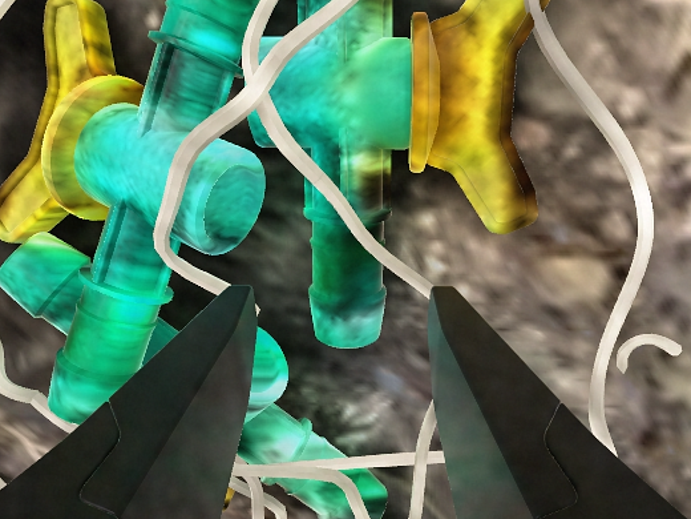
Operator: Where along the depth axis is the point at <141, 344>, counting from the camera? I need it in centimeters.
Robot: 11.0 centimetres
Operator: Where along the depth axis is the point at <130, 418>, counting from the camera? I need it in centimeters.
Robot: 7.0 centimetres
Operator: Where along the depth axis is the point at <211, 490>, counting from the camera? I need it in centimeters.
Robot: 8.5 centimetres
